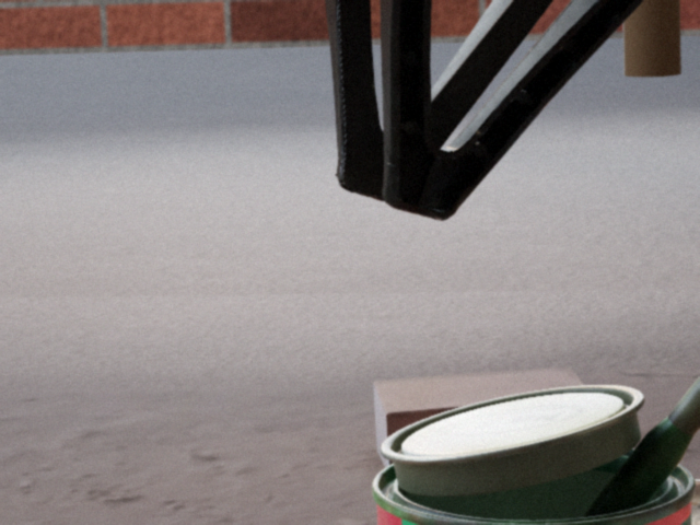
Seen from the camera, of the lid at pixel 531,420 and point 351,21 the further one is the lid at pixel 531,420.
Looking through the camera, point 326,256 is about 183cm away.
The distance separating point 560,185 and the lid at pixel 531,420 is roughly 155cm.
